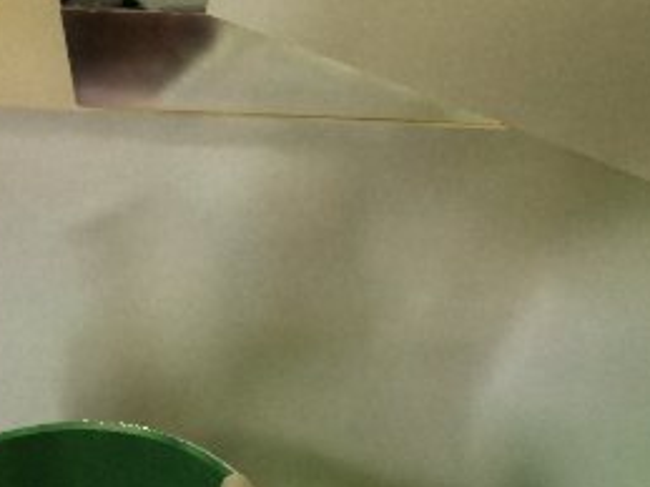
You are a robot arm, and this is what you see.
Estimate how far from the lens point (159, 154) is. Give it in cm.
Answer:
20
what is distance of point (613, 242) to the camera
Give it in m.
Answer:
0.21
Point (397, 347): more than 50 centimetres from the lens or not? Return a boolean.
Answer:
False
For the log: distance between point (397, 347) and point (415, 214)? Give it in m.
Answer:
0.04
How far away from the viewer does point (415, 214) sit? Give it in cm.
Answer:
21
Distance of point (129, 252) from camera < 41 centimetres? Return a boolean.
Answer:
True
